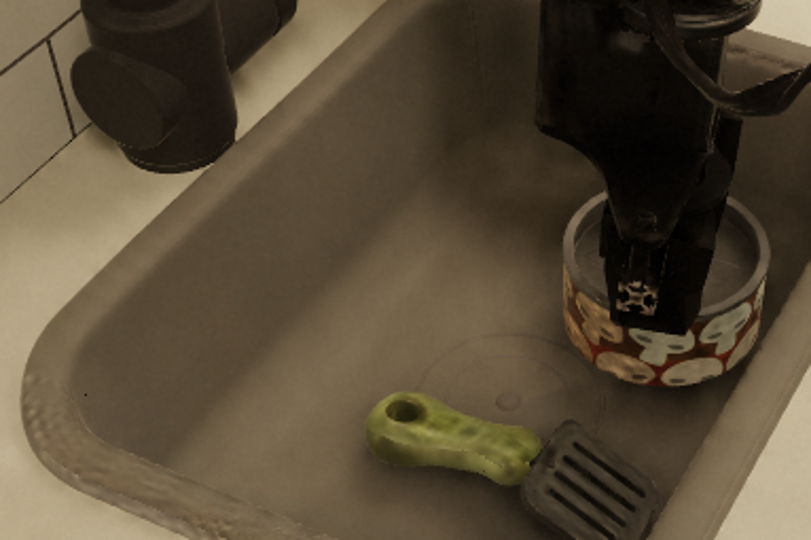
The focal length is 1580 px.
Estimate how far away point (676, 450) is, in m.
0.479
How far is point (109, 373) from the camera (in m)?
0.425
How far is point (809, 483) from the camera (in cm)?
38.5
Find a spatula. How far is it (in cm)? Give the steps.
Location: (604, 524)
Opposite edges: (387, 397), (647, 521)
Apparent size = sqrt((647 - 387)^2 + (521 - 397)^2) = 288 px
Physical size: about 8.5 cm
Distance from the camera = focal length * physical size / apparent size = 1580 * 8.5 / 288 = 46.6 cm
